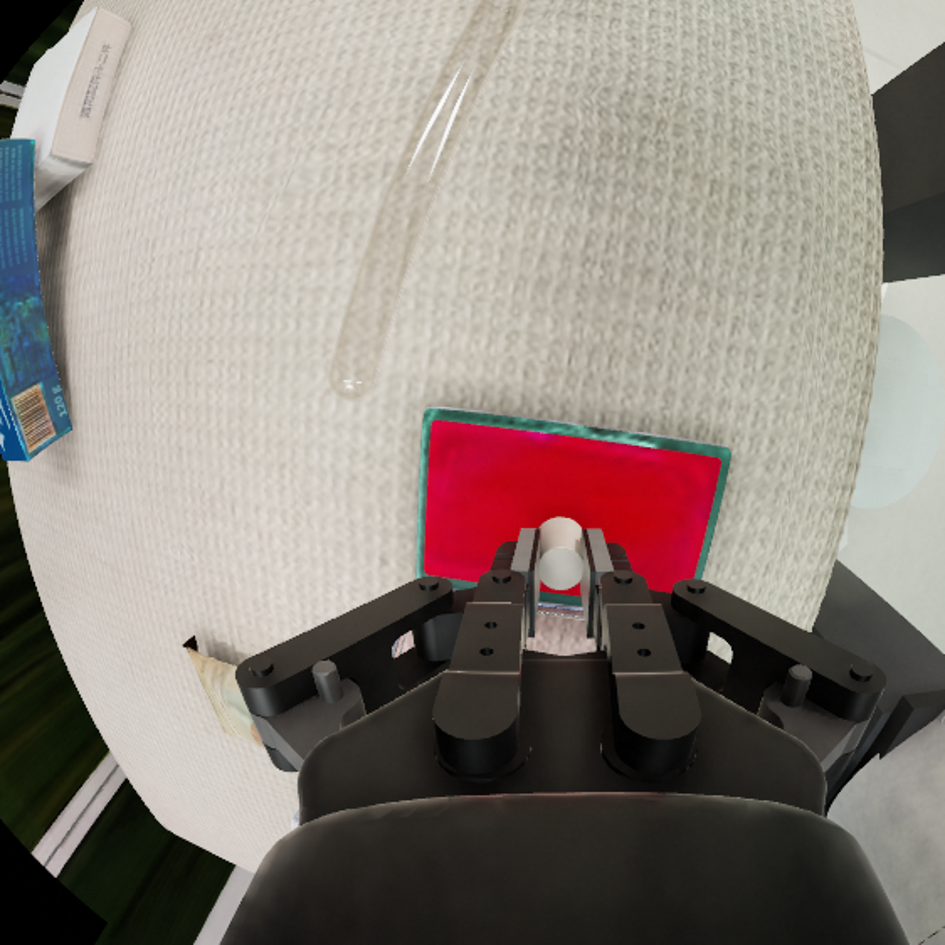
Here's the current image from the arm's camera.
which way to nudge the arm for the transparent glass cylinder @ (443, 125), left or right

left

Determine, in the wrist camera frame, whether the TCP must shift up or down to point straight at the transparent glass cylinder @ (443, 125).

up

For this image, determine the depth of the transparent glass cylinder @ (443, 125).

133 millimetres

